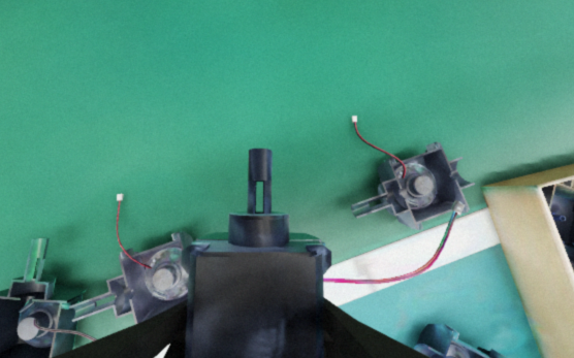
The distance of the black speaker housing at (145, 279) from the open black housing at (457, 206) is about 260 millimeters.
From the viewpoint of this photo, the spot at (353, 34) is 261 millimeters away.
Relative to the camera, the black speaker housing at (145, 279) sits at a depth of 212 millimeters.
The camera sees the open black housing at (457, 206) at a depth of 141 millimeters.
